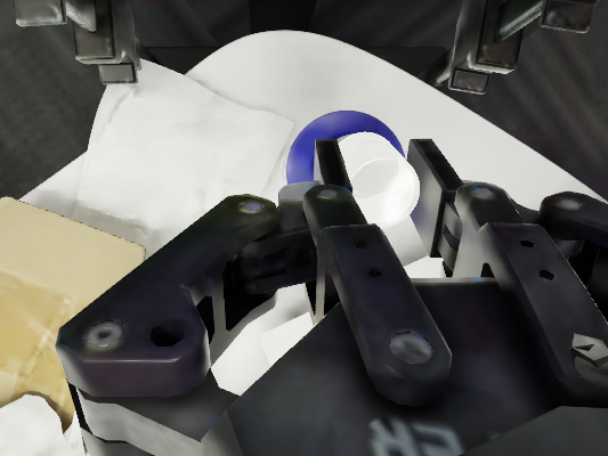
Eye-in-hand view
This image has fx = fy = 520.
So how far is the surface at x=148, y=421 from the surface at x=377, y=294 (cm)? Tell me briefly.
Roughly 4.0 cm.
Depth reading at the surface at x=148, y=421 (cm)? Tell me briefly.
The depth is 7.9 cm.
For this image, determine the depth of the surface at x=534, y=116. Give it in cm. Tell me briefly.
109.9 cm, roughly.
What is the depth value of the surface at x=148, y=17 (cm)? Tell me briefly.
That's 102.9 cm.
Between the surface at x=237, y=27 and the surface at x=377, y=294, which is at greater depth? Tell me briefly.
The surface at x=237, y=27 is further.
Depth estimate for the surface at x=89, y=71, please. Give it in cm. Tell me briefly.
I'd say 102.8 cm.
